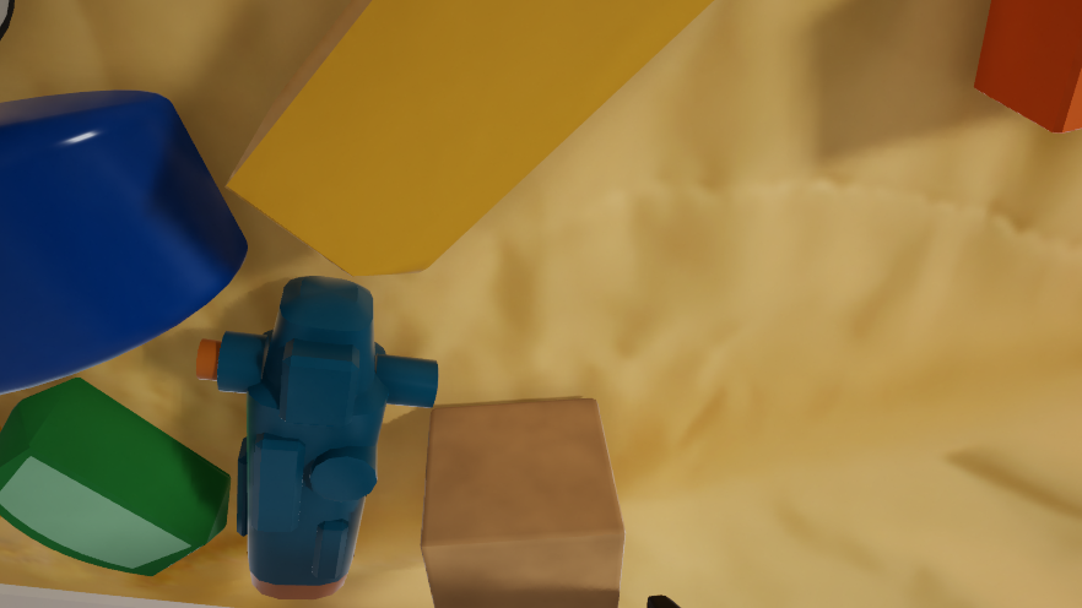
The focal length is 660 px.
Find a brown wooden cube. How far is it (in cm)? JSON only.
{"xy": [553, 510], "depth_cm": 9.7}
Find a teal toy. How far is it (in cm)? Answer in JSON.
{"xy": [313, 343], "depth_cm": 9.0}
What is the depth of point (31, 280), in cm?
7.7
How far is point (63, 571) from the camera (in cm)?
14.9
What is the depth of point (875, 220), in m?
0.097
